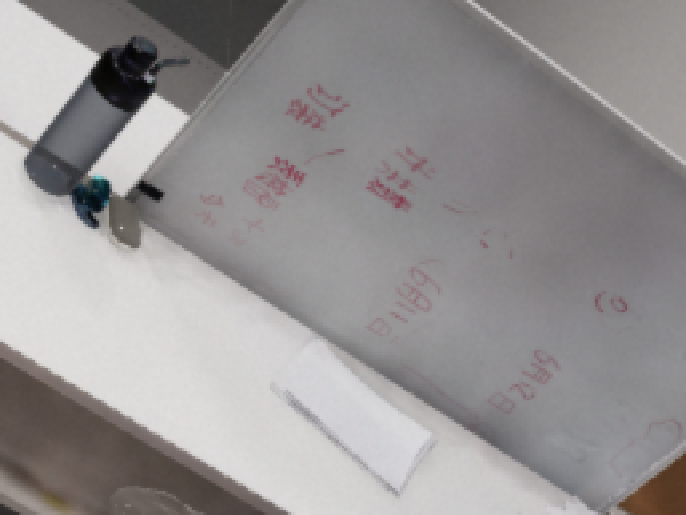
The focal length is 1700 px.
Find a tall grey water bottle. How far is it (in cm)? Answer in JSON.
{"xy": [65, 153], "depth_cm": 216.6}
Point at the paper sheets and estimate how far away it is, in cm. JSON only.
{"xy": [375, 430], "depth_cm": 233.5}
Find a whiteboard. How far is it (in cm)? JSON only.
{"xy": [321, 198], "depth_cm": 227.0}
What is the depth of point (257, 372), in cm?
226.0
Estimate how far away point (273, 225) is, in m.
2.306
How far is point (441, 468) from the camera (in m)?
2.396
